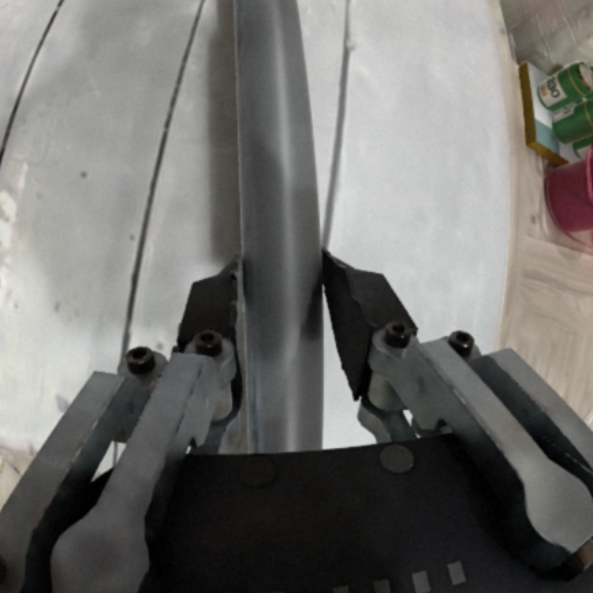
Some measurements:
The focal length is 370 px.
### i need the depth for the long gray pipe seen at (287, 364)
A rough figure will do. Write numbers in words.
Four inches.

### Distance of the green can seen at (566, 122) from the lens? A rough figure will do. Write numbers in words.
Nineteen inches.

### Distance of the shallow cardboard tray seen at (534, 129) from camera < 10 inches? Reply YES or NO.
NO.

